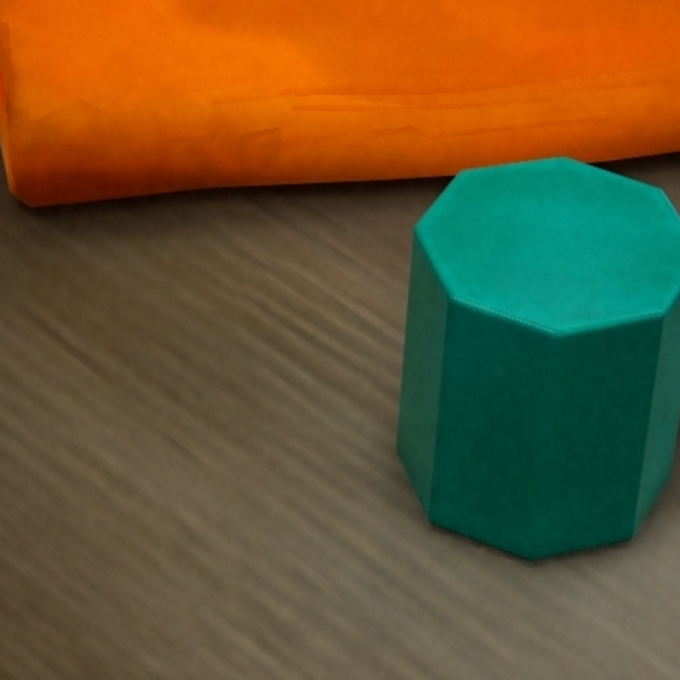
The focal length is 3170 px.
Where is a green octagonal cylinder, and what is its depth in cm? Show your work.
Location: (524, 316)
Opposite edges: (511, 555), (571, 158)
Span in the image = √((571 − 511)² + (555 − 158)²) = 402 px
True span ≈ 5.6 cm
Distance from the camera = focal length × true span / span in the image = 3170 × 5.6 / 402 = 44.2 cm
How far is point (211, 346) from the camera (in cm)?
47.3
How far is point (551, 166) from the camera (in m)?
0.442
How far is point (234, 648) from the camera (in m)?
0.423
